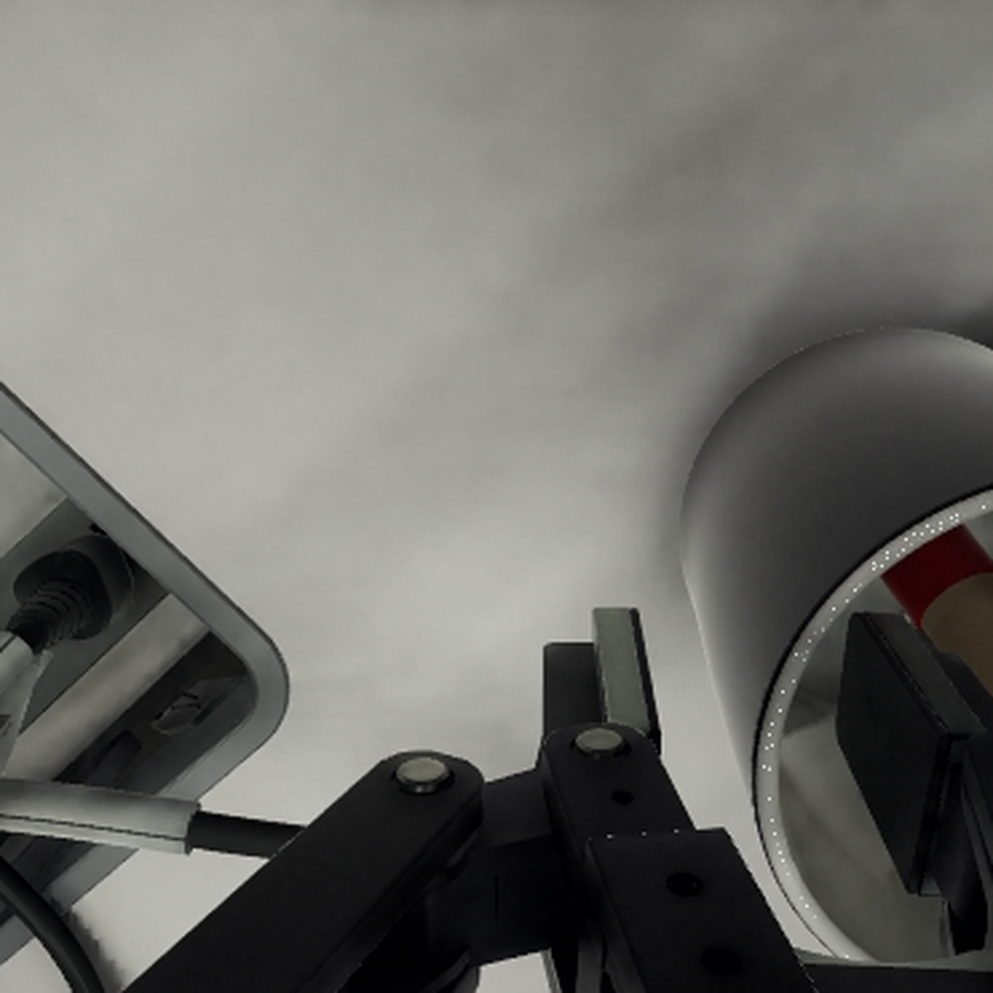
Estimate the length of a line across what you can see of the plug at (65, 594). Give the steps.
True size ≈ 2.1 cm
Endpoints: (50, 554), (82, 639)
Apparent size = sqrt((82 - 50)^2 + (639 - 554)^2) = 91 px
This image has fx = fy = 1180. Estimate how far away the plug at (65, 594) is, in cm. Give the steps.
Distance = focal length * true size / apparent size = 1180 * 2.1 / 91 = 27.2 cm
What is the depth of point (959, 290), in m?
0.227
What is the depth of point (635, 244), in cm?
22.4
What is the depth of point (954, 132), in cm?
21.8
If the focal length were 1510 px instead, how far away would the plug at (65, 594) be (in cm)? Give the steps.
Distance = focal length * true size / apparent size = 1510 * 2.1 / 91 = 34.8 cm
